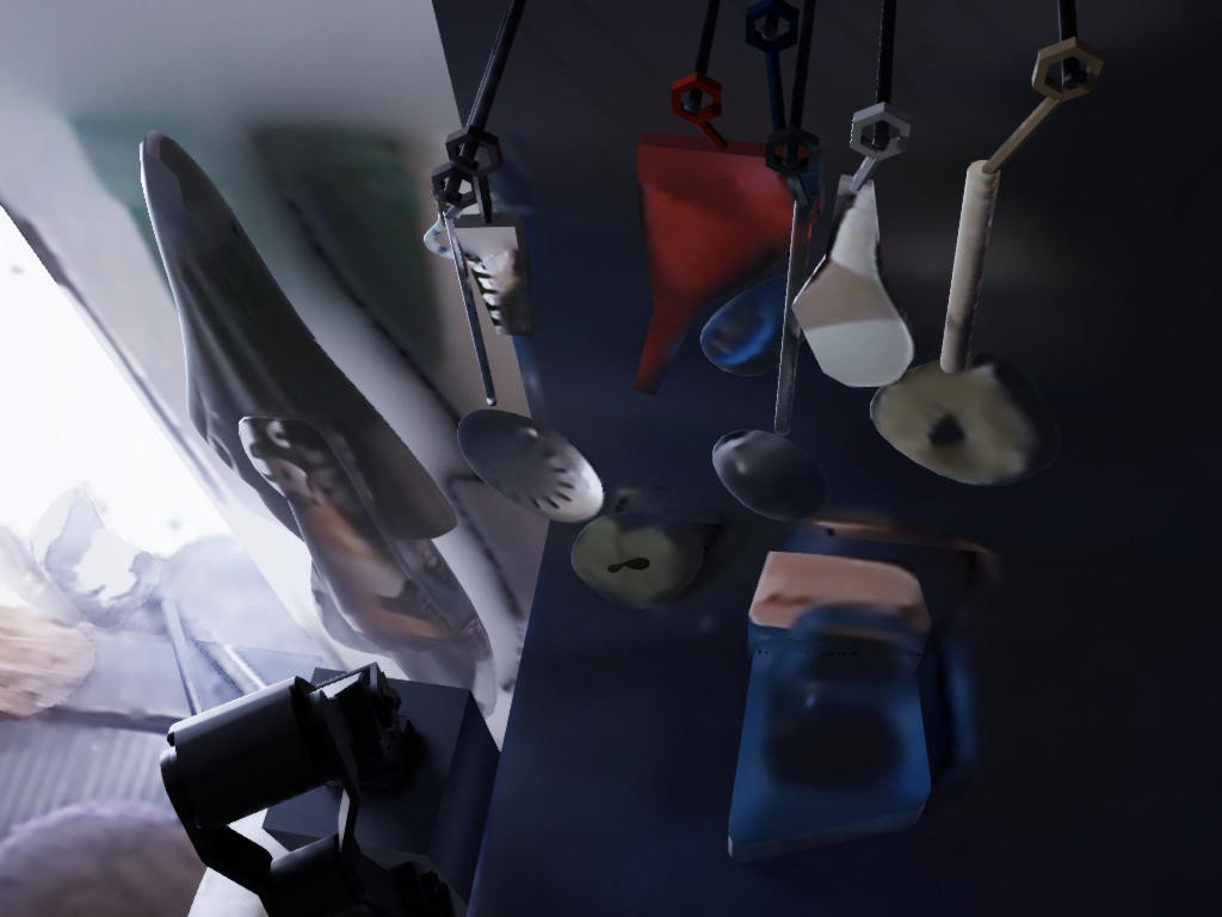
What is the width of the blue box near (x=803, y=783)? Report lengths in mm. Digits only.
144

